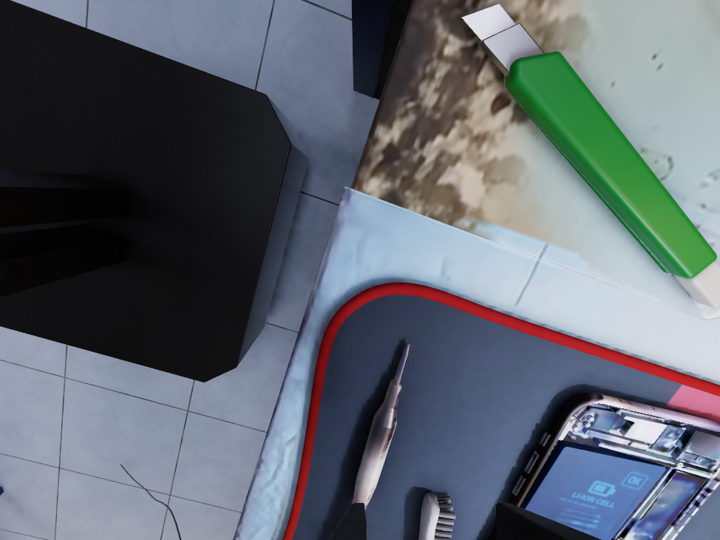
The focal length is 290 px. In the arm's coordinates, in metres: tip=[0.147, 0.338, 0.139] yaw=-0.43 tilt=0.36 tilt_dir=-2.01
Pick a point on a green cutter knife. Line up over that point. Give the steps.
Green cutter knife: at (635, 190)
Spot straight below the gripper: (400, 397)
Offset right in the picture ≈ 0.068 m
Offset up in the picture ≈ 0.081 m
Picture right, in the arm's axes = (cos(yaw), sin(yaw)) = (cos(-0.43), sin(-0.43)) = (0.909, -0.417)
Picture up, in the arm's axes = (-sin(yaw), cos(yaw)) = (0.417, 0.909)
Move = offset right * picture right + offset up * picture up = 0.068 * (0.909, -0.417) + 0.081 * (0.417, 0.909) = (0.096, 0.045) m
Goal = tip + move = (0.147, 0.338) + (0.096, 0.045) = (0.243, 0.383) m
Length of the move = sqrt(0.096^2 + 0.045^2) = 0.106 m
Lined up to begin with (within 0.02 m)? 0.106 >= 0.02, so no
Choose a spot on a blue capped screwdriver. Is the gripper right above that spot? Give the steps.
Blue capped screwdriver: at (375, 461)
Spot straight below the gripper: (400, 397)
Offset right in the picture ≈ -0.011 m
Offset up in the picture ≈ -0.022 m
Picture right, in the arm's axes = (cos(yaw), sin(yaw)) = (cos(-0.43), sin(-0.43)) = (0.909, -0.417)
Picture up, in the arm's axes = (-sin(yaw), cos(yaw)) = (0.417, 0.909)
Move = offset right * picture right + offset up * picture up = -0.011 * (0.909, -0.417) + (-0.022) * (0.417, 0.909) = (-0.019, -0.015) m
Goal = tip + move = (0.147, 0.338) + (-0.019, -0.015) = (0.128, 0.323) m
Length of the move = sqrt((-0.019)^2 + (-0.015)^2) = 0.024 m
Lined up (within 0.02 m)? 0.024 >= 0.02, so no
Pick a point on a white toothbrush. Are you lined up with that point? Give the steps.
White toothbrush: at (429, 539)
Spot straight below the gripper: (400, 397)
Offset right in the picture ≈ 0.014 m
Offset up in the picture ≈ -0.064 m
Picture right, in the arm's axes = (cos(yaw), sin(yaw)) = (cos(-0.43), sin(-0.43)) = (0.909, -0.417)
Picture up, in the arm's axes = (-sin(yaw), cos(yaw)) = (0.417, 0.909)
Move = offset right * picture right + offset up * picture up = 0.014 * (0.909, -0.417) + (-0.064) * (0.417, 0.909) = (-0.014, -0.064) m
Goal = tip + move = (0.147, 0.338) + (-0.014, -0.064) = (0.133, 0.274) m
Length of the move = sqrt((-0.014)^2 + (-0.064)^2) = 0.066 m
Lined up (within 0.02 m)? 0.066 >= 0.02, so no
